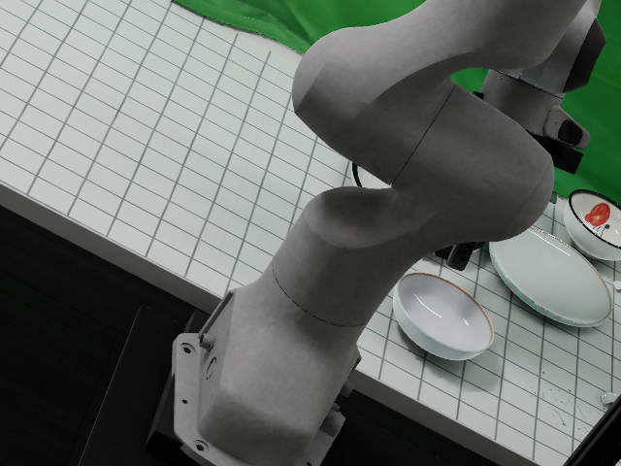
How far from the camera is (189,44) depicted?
94.90 inches

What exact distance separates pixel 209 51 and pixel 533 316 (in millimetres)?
517

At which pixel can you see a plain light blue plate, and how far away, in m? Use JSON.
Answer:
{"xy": [584, 294], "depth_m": 2.404}

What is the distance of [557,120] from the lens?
2.15 metres

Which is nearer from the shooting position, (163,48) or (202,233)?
(202,233)

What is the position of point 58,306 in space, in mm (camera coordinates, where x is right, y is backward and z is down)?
(-405, -3144, 118)

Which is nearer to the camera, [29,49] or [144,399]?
[144,399]

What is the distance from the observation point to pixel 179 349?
1.91 meters

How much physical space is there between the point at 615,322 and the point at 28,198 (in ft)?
2.58

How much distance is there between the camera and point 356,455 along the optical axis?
1.96 metres

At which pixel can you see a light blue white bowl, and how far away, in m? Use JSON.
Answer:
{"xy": [453, 326], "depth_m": 2.199}

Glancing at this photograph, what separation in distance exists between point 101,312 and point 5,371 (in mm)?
266

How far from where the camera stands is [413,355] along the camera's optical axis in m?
2.13

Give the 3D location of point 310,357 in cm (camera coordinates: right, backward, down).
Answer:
(0.0, -182.8, 11.7)

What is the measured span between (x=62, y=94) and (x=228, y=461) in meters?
0.56

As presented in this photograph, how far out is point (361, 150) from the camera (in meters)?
1.73

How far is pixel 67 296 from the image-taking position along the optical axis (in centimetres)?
317.3

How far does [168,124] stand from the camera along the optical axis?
224.6 cm

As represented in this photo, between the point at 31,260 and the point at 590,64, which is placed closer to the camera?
the point at 590,64
